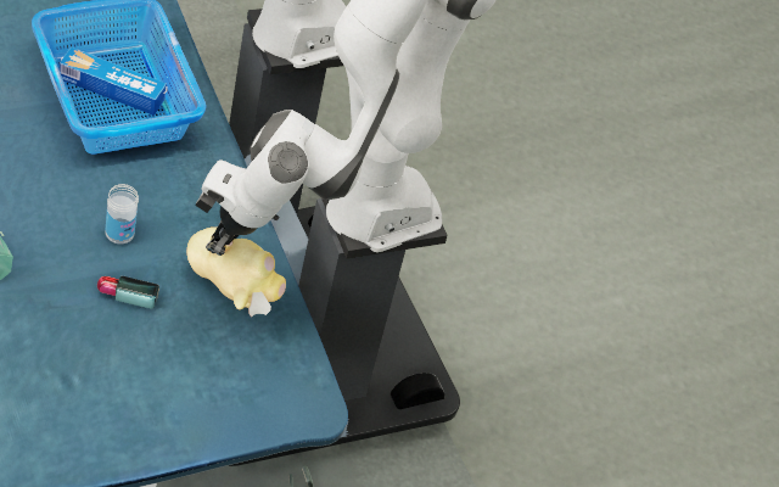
How much jaw opening does the biscuit box require? Use meters.
0.07 metres wide.
Along whichever side is longest, how long is the biscuit box? Use meters.
Best guess, 0.22 metres.
What's the depth of the plastic jar in this frame? Use meters.
Maybe 3.39 metres.
